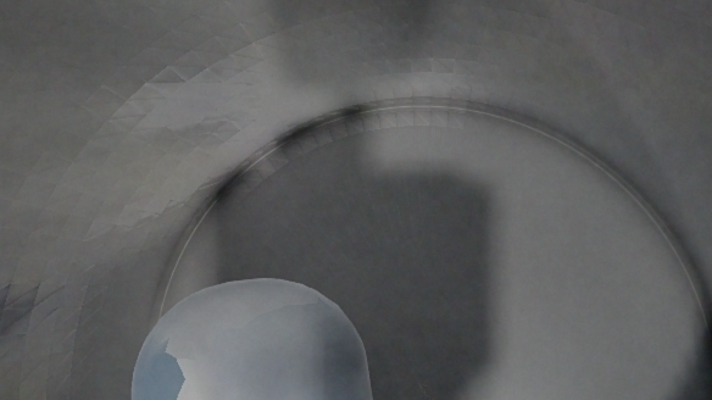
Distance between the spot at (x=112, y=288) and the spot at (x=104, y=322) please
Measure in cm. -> 1.3 cm
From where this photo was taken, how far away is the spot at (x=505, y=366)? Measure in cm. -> Its depth is about 30.5 cm.
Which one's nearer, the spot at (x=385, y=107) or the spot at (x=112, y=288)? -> Going with the spot at (x=112, y=288).
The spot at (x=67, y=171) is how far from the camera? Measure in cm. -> That's 21.4 cm.
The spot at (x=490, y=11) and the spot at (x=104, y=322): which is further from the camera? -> The spot at (x=104, y=322) sits farther back.
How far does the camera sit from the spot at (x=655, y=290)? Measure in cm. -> 30.4 cm, roughly.
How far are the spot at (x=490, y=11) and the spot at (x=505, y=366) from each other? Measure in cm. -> They're about 14.0 cm apart.
